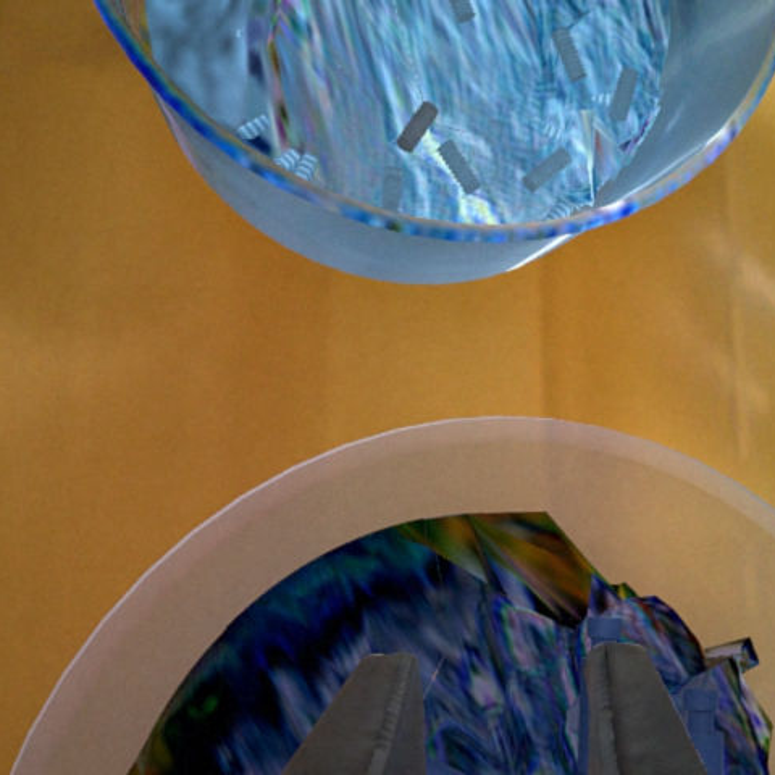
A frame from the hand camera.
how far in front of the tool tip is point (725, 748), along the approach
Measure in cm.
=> 5.8
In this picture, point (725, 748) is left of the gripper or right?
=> right
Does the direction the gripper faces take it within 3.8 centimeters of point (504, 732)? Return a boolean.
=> False
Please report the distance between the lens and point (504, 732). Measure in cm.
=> 18.4
